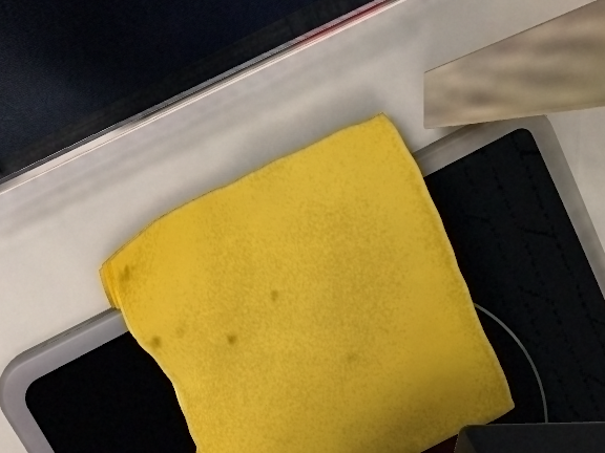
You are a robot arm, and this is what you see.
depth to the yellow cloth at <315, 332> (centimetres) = 18.5
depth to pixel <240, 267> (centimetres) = 18.0
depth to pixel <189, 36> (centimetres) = 69.0
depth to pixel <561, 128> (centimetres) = 20.1
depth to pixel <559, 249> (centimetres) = 20.2
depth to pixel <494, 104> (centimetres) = 14.6
